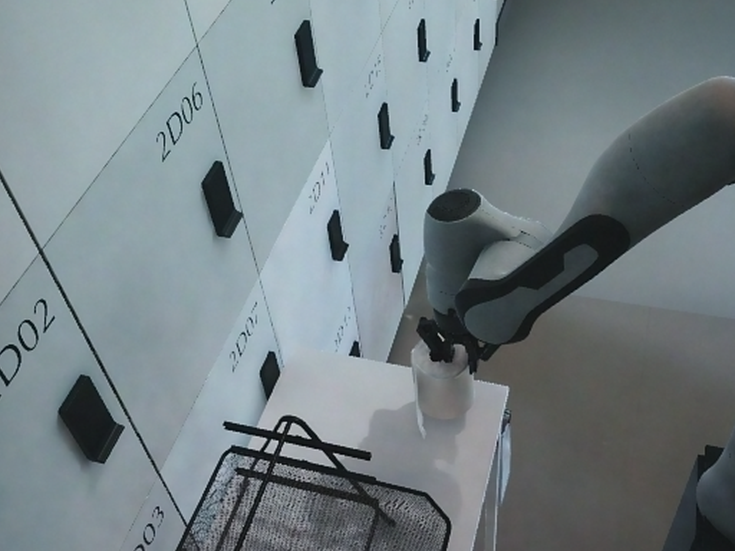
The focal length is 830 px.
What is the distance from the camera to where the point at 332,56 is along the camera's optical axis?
1.569 m

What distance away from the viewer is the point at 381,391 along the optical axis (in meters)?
1.456

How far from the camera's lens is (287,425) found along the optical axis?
3.703ft

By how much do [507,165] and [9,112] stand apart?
2.422 metres

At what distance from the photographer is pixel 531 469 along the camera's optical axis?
7.116 ft

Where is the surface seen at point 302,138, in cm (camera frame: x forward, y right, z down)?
(147.8, -11.7, -24.5)

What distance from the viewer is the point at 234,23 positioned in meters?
1.154

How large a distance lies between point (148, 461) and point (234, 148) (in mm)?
461

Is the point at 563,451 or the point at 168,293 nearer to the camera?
the point at 168,293

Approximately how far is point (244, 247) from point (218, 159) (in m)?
0.180

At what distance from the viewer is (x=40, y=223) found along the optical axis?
810 millimetres

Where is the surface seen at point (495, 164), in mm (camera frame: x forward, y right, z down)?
(3016, 465, -403)

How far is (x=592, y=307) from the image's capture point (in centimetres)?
252.1

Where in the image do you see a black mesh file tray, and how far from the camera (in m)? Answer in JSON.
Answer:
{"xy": [429, 500], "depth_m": 1.154}

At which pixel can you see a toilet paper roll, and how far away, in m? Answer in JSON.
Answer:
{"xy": [445, 391], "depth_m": 1.299}

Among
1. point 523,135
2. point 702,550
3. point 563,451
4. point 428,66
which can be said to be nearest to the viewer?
point 702,550

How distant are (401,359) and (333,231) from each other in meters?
0.835

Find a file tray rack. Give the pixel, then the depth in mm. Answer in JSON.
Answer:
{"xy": [315, 444], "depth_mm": 1144}

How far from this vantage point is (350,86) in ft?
5.599

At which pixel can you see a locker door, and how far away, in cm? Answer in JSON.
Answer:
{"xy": [274, 13], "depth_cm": 128.2}

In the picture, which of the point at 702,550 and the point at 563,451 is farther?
the point at 563,451
